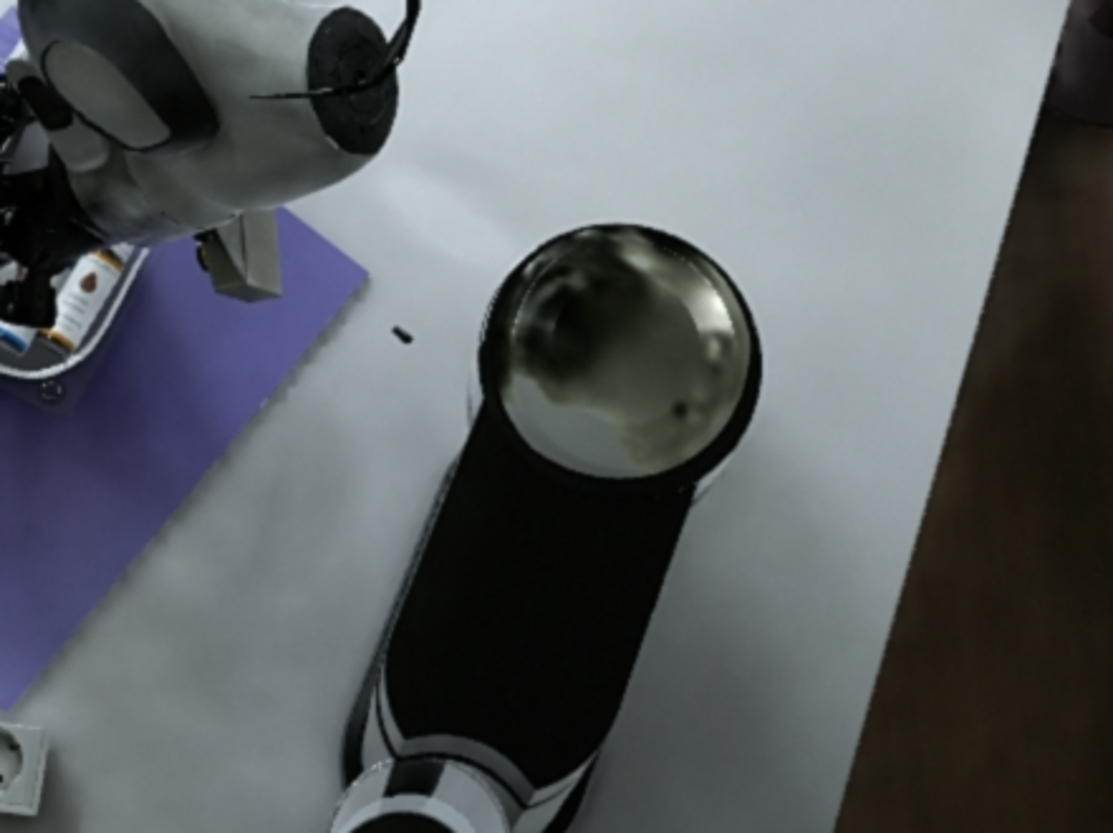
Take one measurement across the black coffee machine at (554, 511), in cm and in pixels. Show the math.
Actual size ≈ 28.1 cm
Endpoints: (447, 759), (675, 234)
Apparent size = √((675 − 447)² + (759 − 234)²) = 572 px
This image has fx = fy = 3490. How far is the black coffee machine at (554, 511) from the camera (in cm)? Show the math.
Depth = focal length × actual size / apparent size = 3490 × 28.1 / 572 = 171.4 cm
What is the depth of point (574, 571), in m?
1.696
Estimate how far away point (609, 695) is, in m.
1.687
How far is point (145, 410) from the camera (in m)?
1.982
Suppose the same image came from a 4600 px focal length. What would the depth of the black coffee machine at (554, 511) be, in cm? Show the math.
Depth = focal length × actual size / apparent size = 4600 × 28.1 / 572 = 226.0 cm
